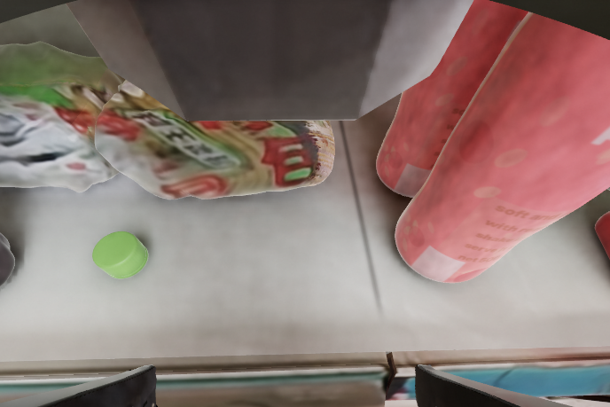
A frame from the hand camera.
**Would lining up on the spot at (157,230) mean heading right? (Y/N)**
N

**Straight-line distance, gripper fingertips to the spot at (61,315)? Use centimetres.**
17.0

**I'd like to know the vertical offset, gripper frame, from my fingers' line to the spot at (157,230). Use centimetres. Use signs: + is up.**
4.6

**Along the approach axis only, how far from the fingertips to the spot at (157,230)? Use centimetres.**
12.1

